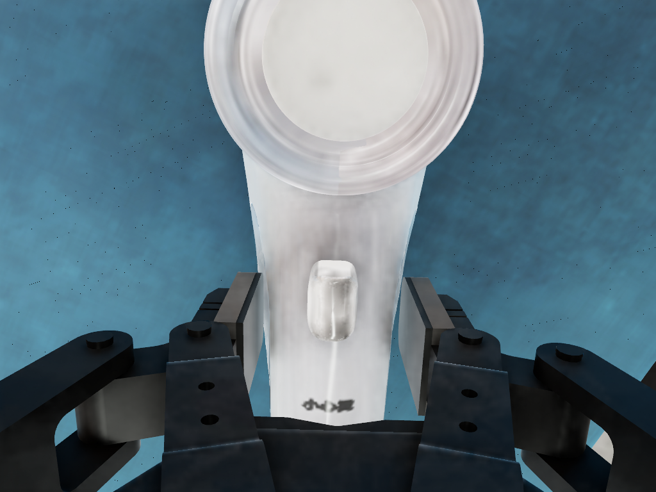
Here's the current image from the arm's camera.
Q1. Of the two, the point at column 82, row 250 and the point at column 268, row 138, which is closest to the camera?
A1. the point at column 268, row 138

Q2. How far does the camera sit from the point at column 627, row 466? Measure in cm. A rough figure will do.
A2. 9 cm

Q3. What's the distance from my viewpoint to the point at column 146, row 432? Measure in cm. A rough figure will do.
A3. 11 cm

